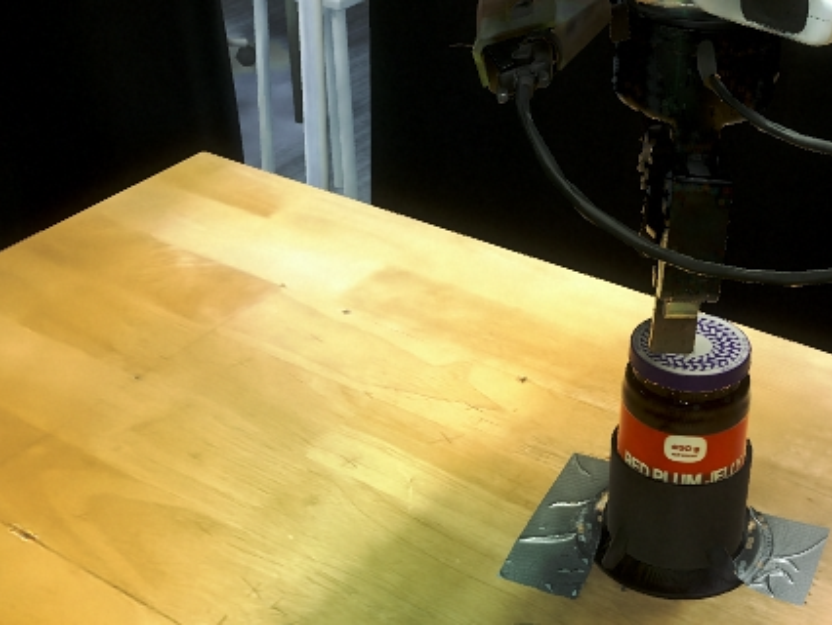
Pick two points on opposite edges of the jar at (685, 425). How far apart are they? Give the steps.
True size ≈ 6.9 cm
Opposite edges: (619, 419), (747, 432)
Size in the image = √((747 − 619)² + (432 − 419)²) = 129 px
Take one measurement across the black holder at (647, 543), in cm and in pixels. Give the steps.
True size ≈ 8.7 cm
Opposite edges: (605, 507), (749, 524)
Size in the image = √((749 − 605)² + (524 − 507)²) = 145 px
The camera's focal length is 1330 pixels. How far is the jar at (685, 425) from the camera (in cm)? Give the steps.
Depth = focal length × true size / size in the image = 1330 × 6.9 / 129 = 71.1 cm
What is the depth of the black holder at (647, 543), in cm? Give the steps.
Depth = focal length × true size / size in the image = 1330 × 8.7 / 145 = 79.8 cm
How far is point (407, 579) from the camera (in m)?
0.759
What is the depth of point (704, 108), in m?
0.590
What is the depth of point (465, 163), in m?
1.387
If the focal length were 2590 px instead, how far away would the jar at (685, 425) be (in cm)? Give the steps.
Depth = focal length × true size / size in the image = 2590 × 6.9 / 129 = 138.5 cm
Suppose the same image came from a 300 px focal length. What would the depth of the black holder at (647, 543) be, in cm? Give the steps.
Depth = focal length × true size / size in the image = 300 × 8.7 / 145 = 18.0 cm
